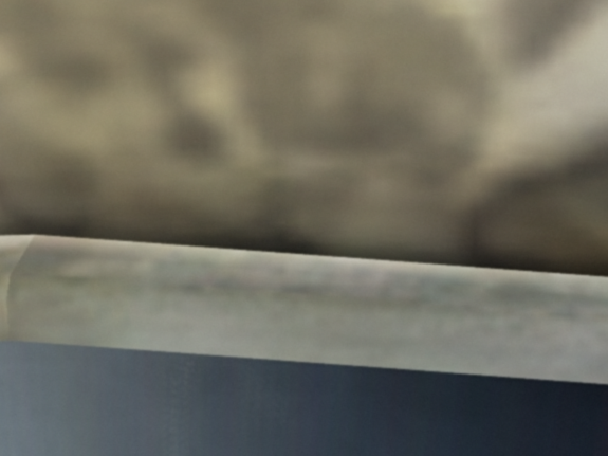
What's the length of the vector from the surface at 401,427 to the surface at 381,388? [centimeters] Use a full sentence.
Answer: The straight-line distance between the surface at 401,427 and the surface at 381,388 is 0.3 cm.
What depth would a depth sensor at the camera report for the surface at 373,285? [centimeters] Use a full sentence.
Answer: The surface at 373,285 appears at a camera distance of 6.8 cm.
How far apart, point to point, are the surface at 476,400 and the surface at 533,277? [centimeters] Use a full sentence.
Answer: Measured in 3D, the distance from the surface at 476,400 to the surface at 533,277 is 0.8 cm.
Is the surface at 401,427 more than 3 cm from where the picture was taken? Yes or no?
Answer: yes
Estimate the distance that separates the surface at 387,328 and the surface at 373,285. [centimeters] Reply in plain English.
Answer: Straight-line distance, the surface at 387,328 to the surface at 373,285: 0.3 cm.
